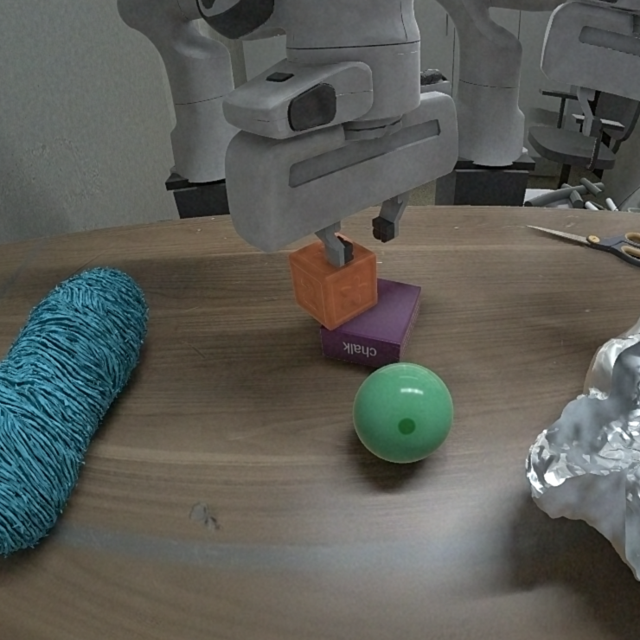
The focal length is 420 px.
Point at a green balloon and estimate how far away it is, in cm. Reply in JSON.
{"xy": [394, 427], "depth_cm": 25.6}
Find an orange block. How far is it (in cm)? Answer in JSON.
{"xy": [318, 297], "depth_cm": 34.6}
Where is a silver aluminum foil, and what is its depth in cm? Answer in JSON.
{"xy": [620, 455], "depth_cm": 26.6}
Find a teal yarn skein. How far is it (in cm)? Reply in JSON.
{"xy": [74, 382], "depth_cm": 27.4}
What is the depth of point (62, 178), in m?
0.886
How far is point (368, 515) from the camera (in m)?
0.267
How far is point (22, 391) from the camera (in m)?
0.237
